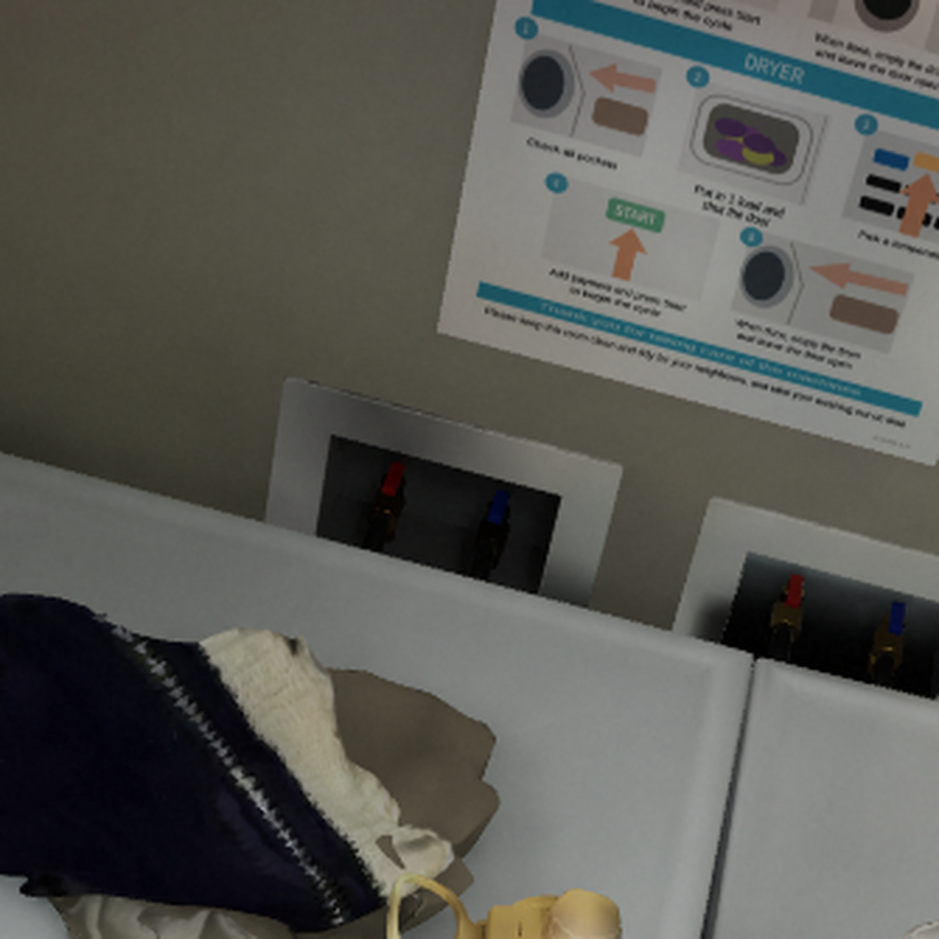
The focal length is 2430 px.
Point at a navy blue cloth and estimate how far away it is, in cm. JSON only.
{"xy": [250, 744], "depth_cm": 150.3}
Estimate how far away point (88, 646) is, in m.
1.50
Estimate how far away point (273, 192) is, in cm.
181.4
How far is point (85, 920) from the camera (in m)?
1.51
